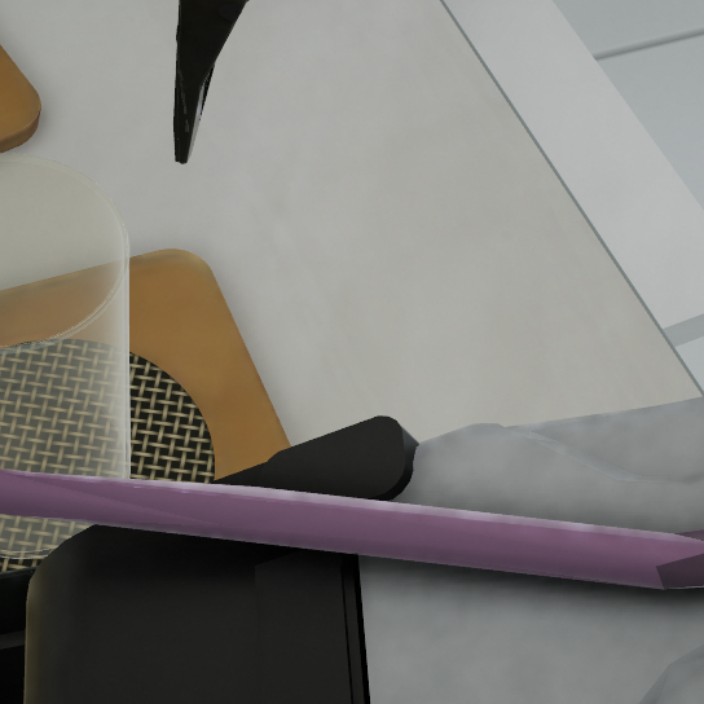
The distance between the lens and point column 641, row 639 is 22 centimetres.
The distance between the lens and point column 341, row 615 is 24 centimetres.
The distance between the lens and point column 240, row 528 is 24 centimetres.
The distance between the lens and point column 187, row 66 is 49 centimetres.
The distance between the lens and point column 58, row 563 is 27 centimetres.
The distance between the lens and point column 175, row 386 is 66 centimetres.
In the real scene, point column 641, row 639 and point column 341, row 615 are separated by 4 centimetres, point to point.
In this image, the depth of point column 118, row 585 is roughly 26 centimetres.
